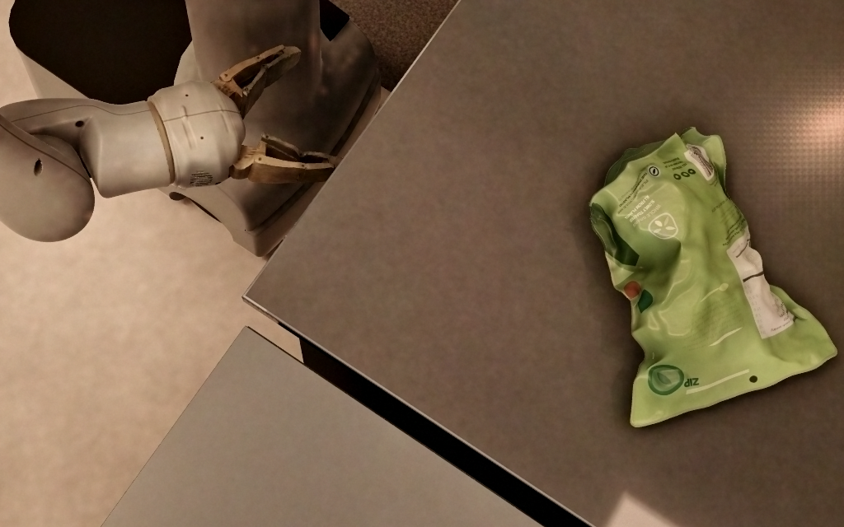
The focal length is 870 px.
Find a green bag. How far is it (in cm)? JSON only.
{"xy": [709, 328], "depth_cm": 61.0}
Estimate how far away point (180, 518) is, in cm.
59.8
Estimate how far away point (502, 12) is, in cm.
71.8
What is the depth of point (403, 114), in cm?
68.5
